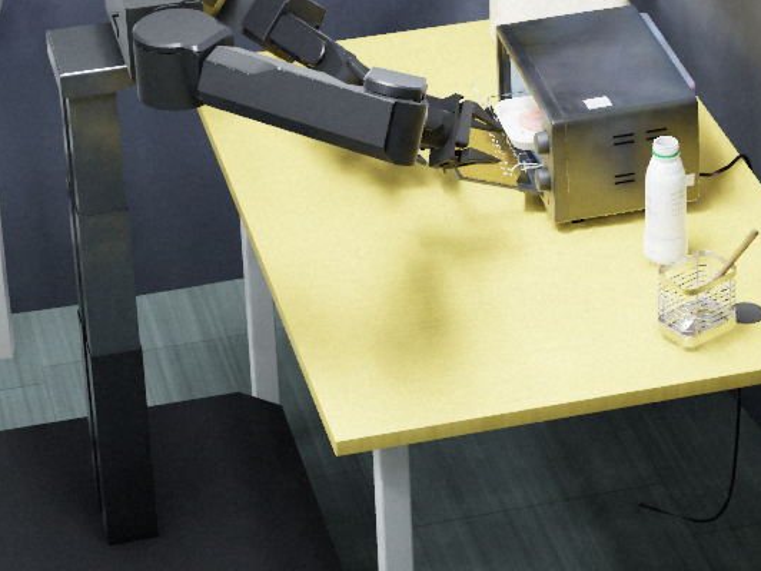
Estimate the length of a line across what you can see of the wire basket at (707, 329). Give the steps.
Real size ≈ 14.1 cm
Edge pixels: (697, 250), (697, 346)
Size in the image = 346 - 250 = 96 px
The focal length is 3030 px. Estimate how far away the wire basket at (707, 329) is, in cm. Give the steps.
Depth = focal length * real size / size in the image = 3030 * 14.1 / 96 = 445.0 cm
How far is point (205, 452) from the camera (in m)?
4.995
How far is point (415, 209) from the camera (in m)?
4.689
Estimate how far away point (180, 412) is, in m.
5.104
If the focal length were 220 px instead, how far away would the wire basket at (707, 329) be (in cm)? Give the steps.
Depth = focal length * real size / size in the image = 220 * 14.1 / 96 = 32.3 cm
